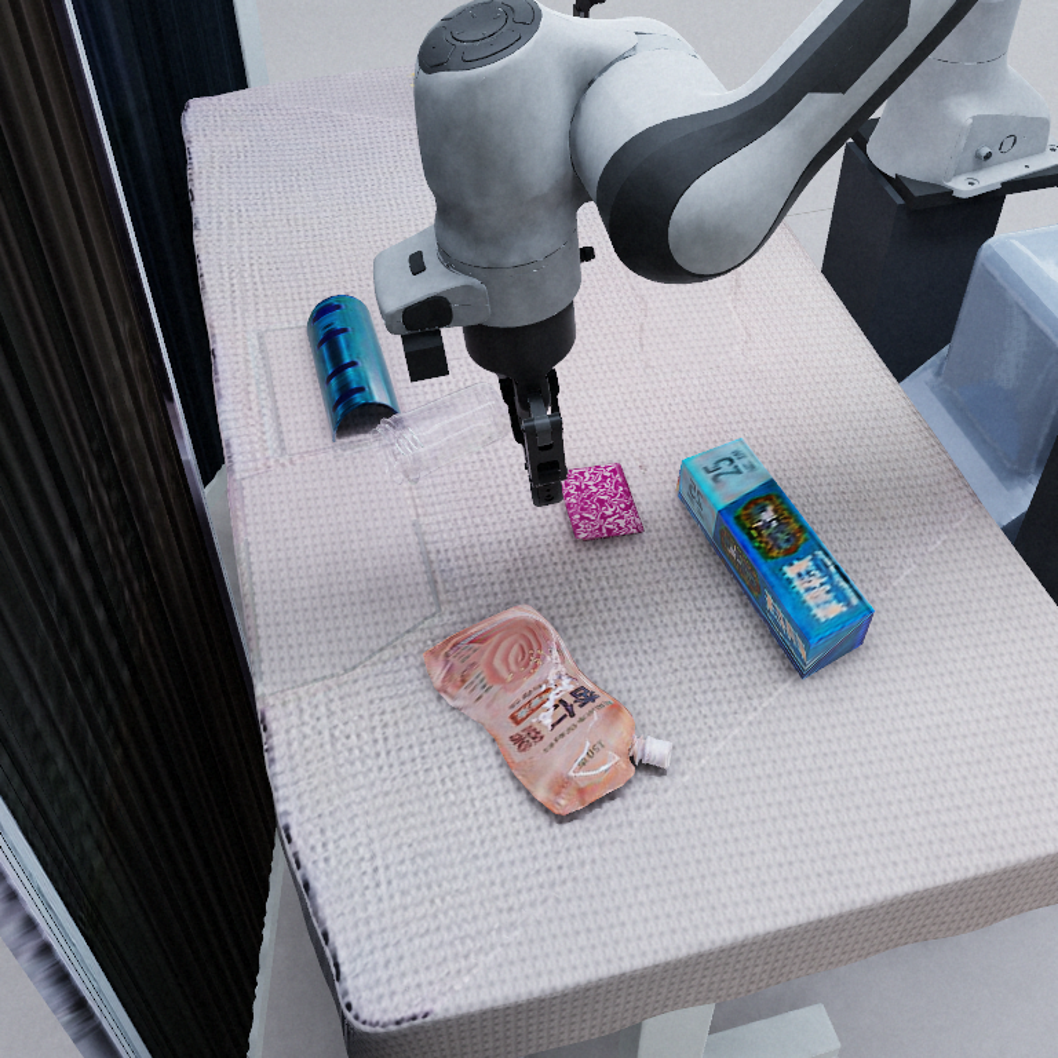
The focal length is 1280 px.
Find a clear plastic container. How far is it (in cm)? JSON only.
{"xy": [456, 430], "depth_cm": 111.9}
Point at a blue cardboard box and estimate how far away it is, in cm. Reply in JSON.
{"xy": [783, 557], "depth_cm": 101.7}
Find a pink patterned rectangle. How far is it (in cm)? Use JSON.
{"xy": [599, 496], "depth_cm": 112.1}
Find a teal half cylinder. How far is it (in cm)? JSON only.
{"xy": [340, 353], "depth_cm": 120.7}
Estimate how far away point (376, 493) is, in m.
1.13
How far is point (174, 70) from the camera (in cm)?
168.9
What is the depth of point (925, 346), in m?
1.62
